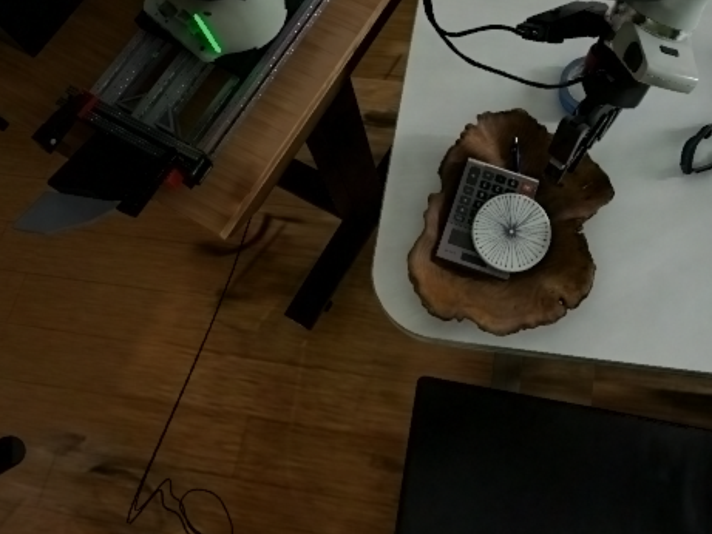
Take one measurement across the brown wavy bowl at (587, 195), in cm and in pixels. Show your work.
True size ≈ 28.6 cm
Edges: (479, 328), (548, 132)
Size in the image = √((548 − 479)² + (328 − 132)²) = 208 px
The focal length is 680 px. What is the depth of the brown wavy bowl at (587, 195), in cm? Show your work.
Depth = focal length × true size / size in the image = 680 × 28.6 / 208 = 93.5 cm
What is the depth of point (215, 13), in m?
0.927
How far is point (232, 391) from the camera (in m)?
1.614
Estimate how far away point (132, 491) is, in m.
1.551
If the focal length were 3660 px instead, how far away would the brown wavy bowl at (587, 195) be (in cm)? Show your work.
Depth = focal length × true size / size in the image = 3660 × 28.6 / 208 = 503.2 cm
